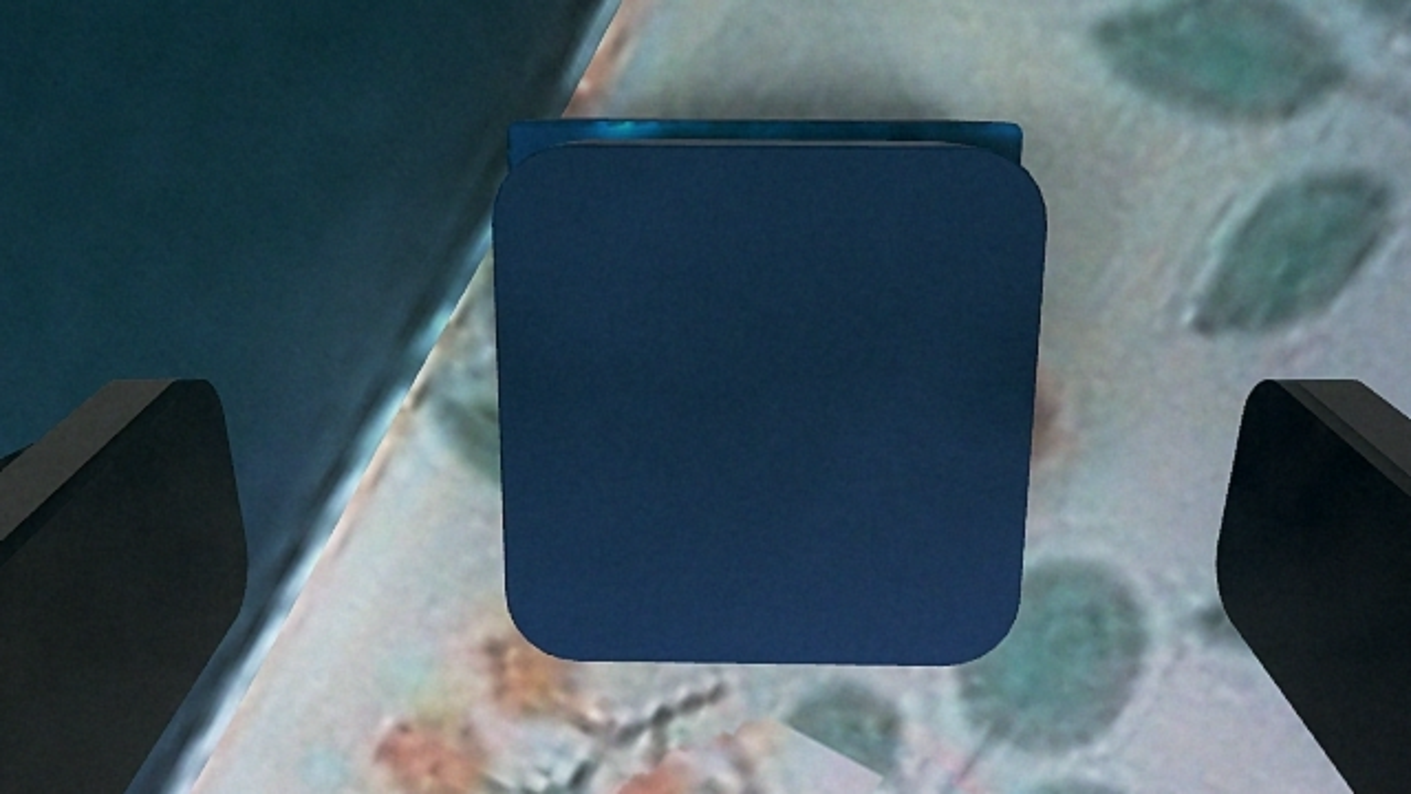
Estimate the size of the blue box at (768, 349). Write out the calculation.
True size ≈ 6.4 cm
Endpoints: (766, 663), (770, 119)
Size in pixels = √((770 - 766)² + (663 - 119)²) = 544 px
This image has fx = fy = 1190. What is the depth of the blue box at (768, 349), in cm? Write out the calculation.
Depth = focal length · true size / size in pixels = 1190 · 6.4 / 544 = 14.0 cm
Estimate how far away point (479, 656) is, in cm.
20.3
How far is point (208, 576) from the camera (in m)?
0.097
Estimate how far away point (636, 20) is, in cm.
17.8
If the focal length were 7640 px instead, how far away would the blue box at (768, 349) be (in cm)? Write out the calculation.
Depth = focal length · true size / size in pixels = 7640 · 6.4 / 544 = 89.9 cm
